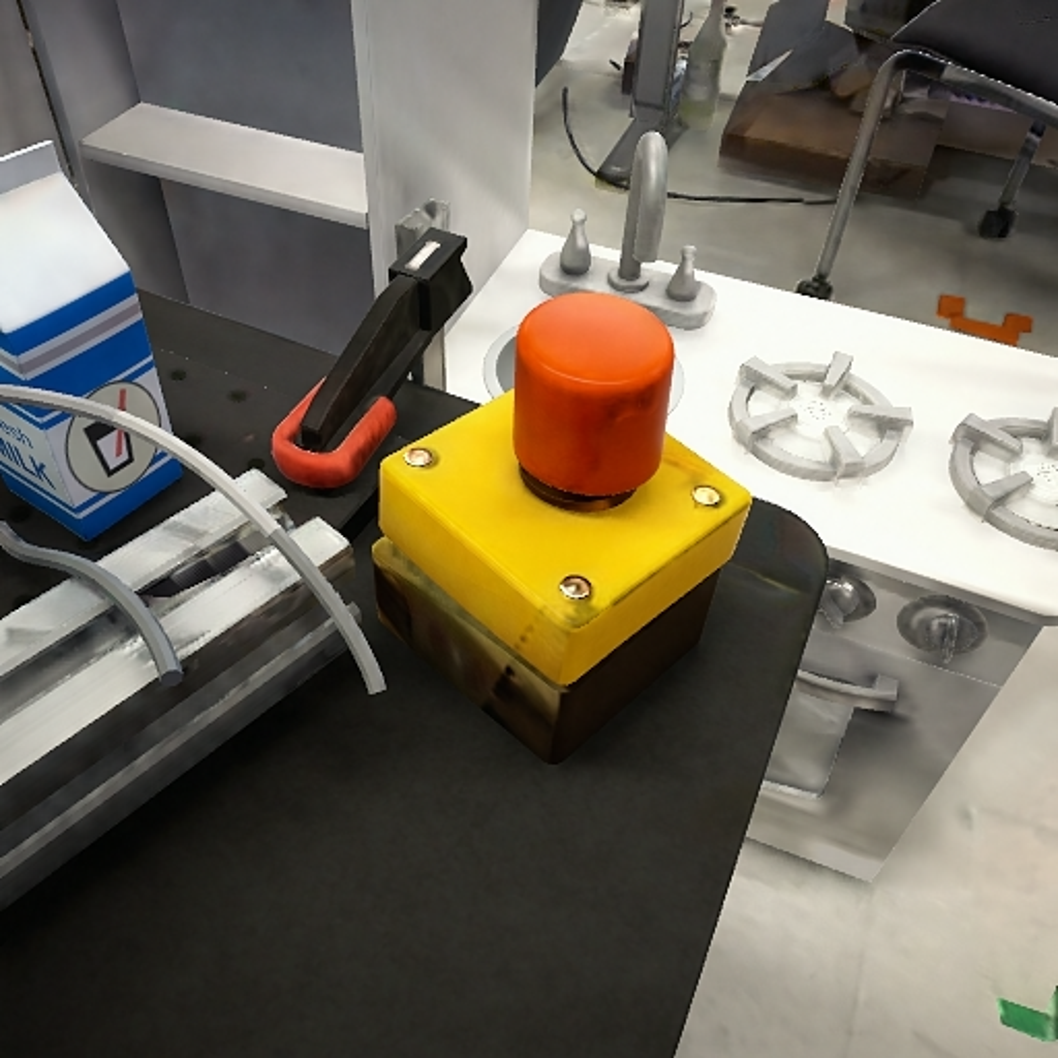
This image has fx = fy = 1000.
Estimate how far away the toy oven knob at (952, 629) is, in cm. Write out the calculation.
Physical size ≈ 3.2 cm
Endpoints: (932, 646), (966, 618)
Size in the image = √((966 - 932)² + (646 - 618)²) = 44 px
Distance = focal length × physical size / size in the image = 1000 × 3.2 / 44 = 72.7 cm
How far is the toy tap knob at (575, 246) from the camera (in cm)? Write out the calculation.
Physical size ≈ 5.4 cm
Endpoints: (575, 210), (575, 274)
Size in the image = 274 - 210 = 64 px
Distance = focal length × physical size / size in the image = 1000 × 5.4 / 64 = 84.4 cm
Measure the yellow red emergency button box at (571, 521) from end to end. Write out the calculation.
Physical size ≈ 9.6 cm
Endpoints: (464, 415), (696, 644)
Size in the image = √((696 - 464)² + (644 - 415)²) = 326 px
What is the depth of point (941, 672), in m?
0.741
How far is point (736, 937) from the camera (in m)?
0.948
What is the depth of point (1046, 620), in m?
0.659
